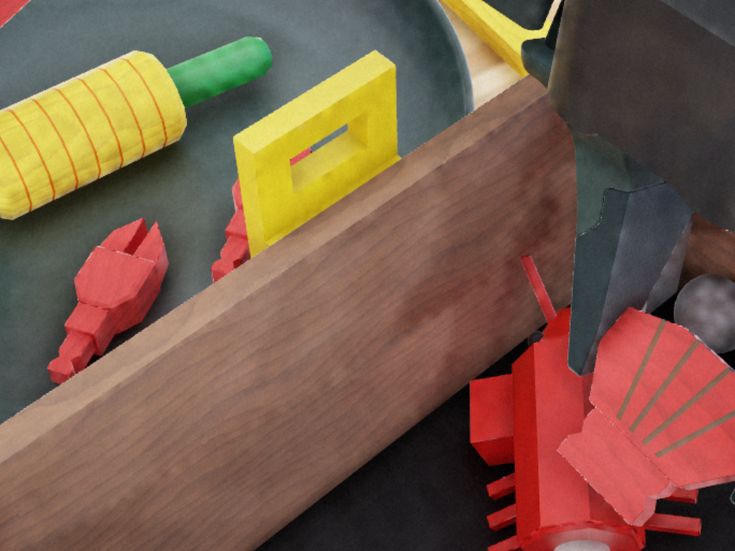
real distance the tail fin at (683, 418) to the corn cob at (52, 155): 22.5 cm
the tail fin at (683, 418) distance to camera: 30.3 cm
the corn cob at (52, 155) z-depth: 43.8 cm
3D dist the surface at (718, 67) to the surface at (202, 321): 13.9 cm
